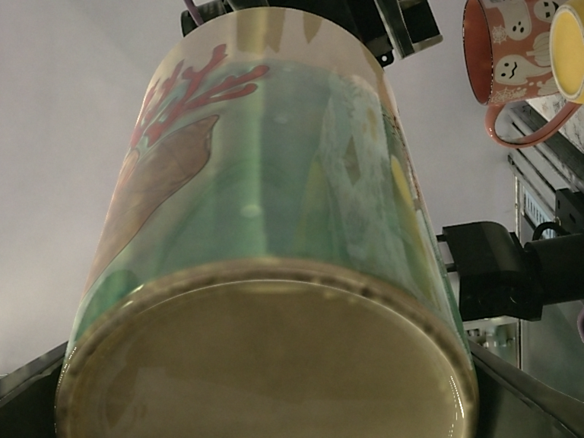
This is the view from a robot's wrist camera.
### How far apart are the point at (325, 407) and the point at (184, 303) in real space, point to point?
3.3 cm

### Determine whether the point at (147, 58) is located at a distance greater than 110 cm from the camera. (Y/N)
N

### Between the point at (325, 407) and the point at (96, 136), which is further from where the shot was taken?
the point at (96, 136)

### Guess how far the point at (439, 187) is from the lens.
91.0 cm

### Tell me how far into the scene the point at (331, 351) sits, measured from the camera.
10.5 cm

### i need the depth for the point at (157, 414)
11.1 cm

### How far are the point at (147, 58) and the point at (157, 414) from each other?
75.8 cm

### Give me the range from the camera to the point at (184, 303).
9.9 cm

